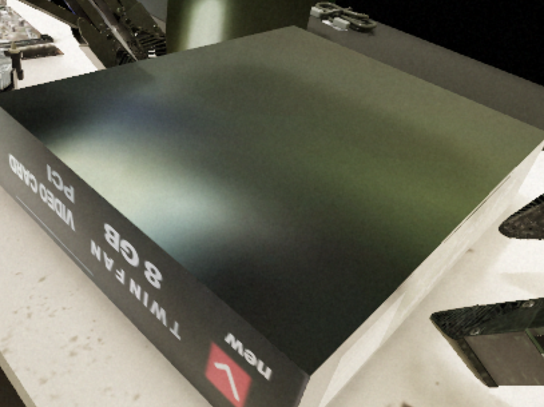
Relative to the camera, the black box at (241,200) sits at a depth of 28.2 centimetres.
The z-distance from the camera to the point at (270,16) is 61.6 centimetres.
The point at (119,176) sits 27.8 centimetres from the camera.
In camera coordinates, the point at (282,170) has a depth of 31.3 centimetres.
